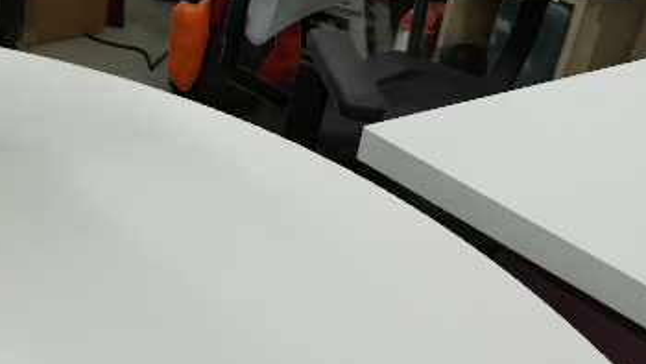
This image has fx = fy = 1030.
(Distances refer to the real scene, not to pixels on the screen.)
Straight-line distance, the spot at pixel [87, 84] to the spot at pixel [52, 303]: 260 mm.
Measured from the camera, the spot at pixel [52, 303] is 468 mm away.
The range from the camera to the spot at pixel [202, 239] is 545 mm.
The actual distance between the spot at pixel [334, 150] and the spot at pixel [251, 17] is close to 201 mm.
The z-distance from the camera to the spot at pixel [251, 17] is 1304 mm.
